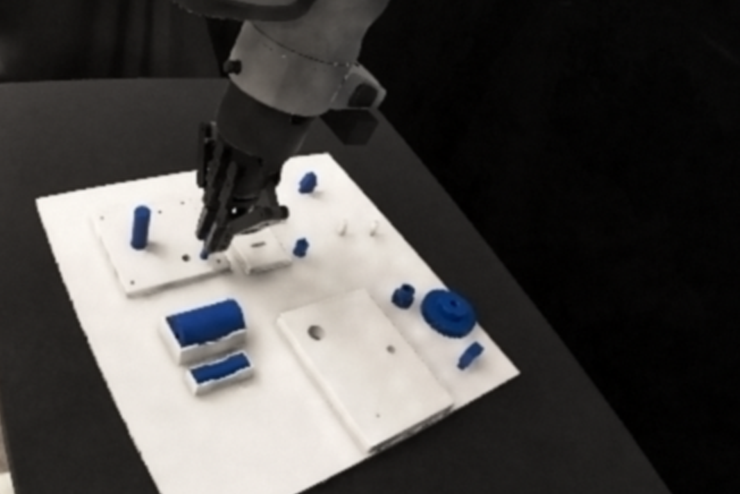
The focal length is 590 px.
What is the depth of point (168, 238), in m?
0.549
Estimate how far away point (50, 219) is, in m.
0.515
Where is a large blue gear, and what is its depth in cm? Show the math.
Location: (451, 306)
Edge pixels: (423, 297), (471, 329)
Span in pixels = √((471 - 423)² + (329 - 297)²) = 58 px
Real span ≈ 6.1 cm
Distance from the camera = focal length · real span / span in pixels = 590 · 6.1 / 58 = 62.1 cm
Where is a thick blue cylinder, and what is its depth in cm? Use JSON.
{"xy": [220, 326], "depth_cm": 48.0}
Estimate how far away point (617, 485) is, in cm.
57.0
